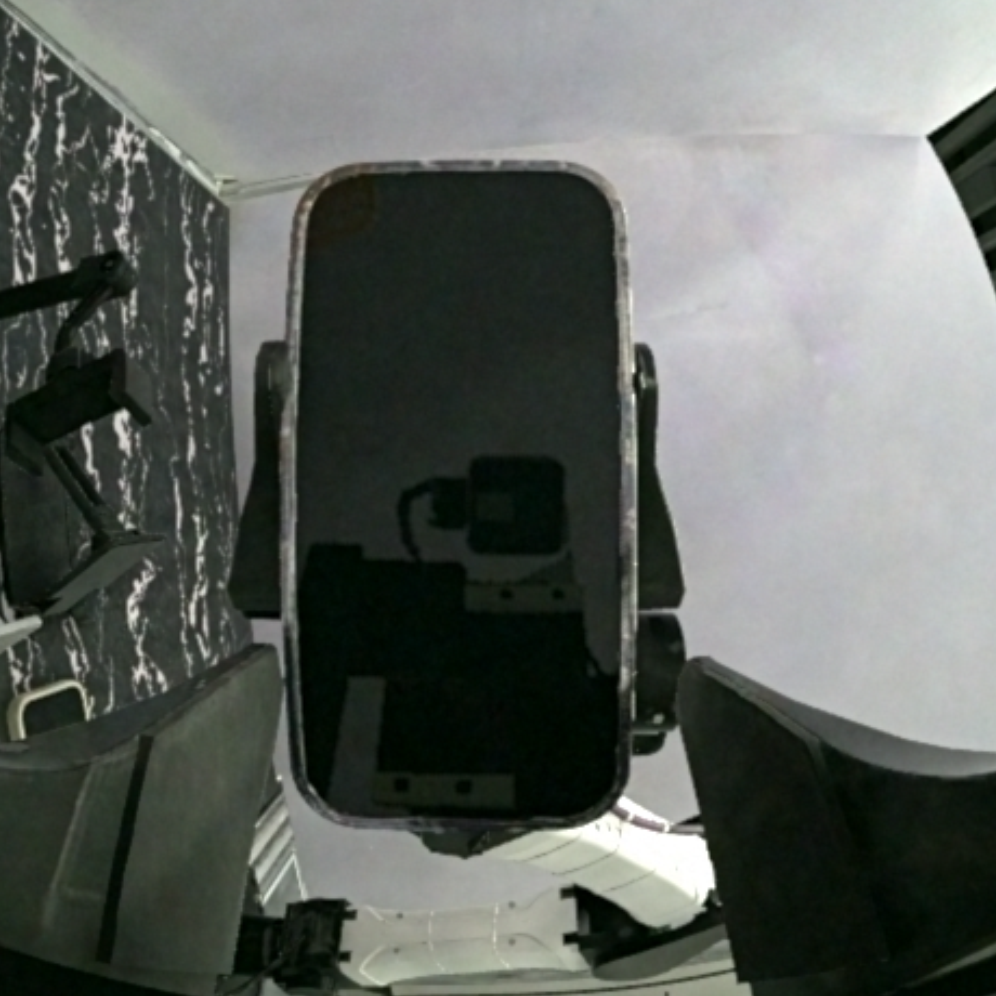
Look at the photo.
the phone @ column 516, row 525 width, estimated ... 8 centimetres
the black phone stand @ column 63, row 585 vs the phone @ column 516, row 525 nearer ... The phone
